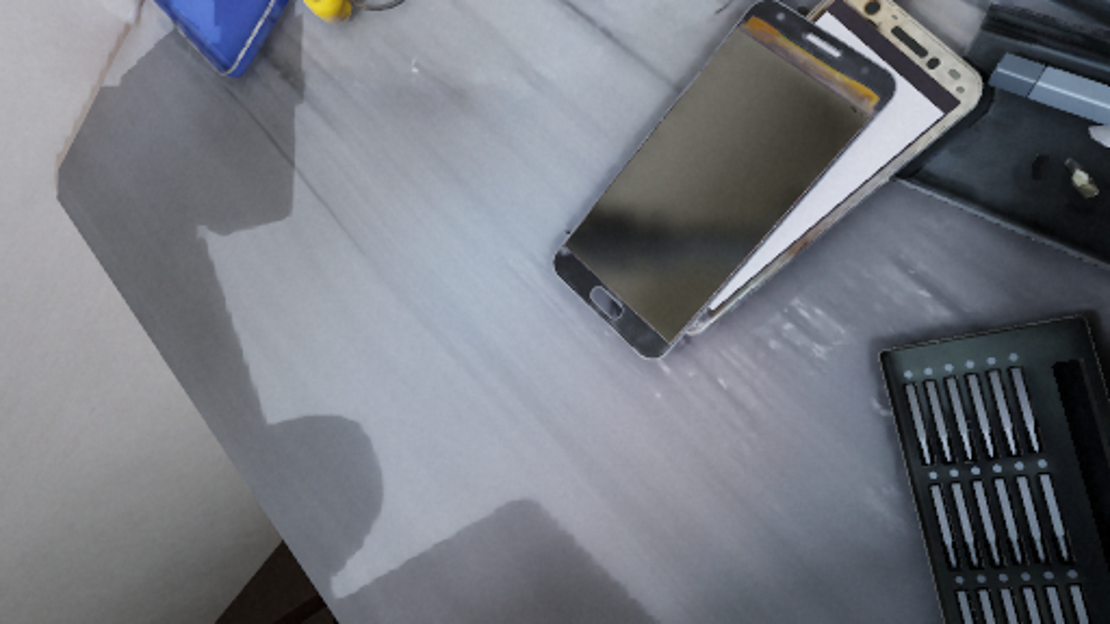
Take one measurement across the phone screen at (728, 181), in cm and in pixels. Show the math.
True span ≈ 6.7 cm
Opposite edges: (659, 120), (780, 227)
Apparent span = √((780 − 659)² + (227 − 120)²) = 162 px
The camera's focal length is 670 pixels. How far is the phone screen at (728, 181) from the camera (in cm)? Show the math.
Distance from the camera = focal length × true span / apparent span = 670 × 6.7 / 162 = 27.7 cm
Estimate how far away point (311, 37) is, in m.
0.37
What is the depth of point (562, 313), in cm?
30.3
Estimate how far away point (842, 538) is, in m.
0.25
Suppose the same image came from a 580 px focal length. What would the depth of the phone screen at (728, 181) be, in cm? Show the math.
Distance from the camera = focal length × true span / apparent span = 580 × 6.7 / 162 = 24.0 cm
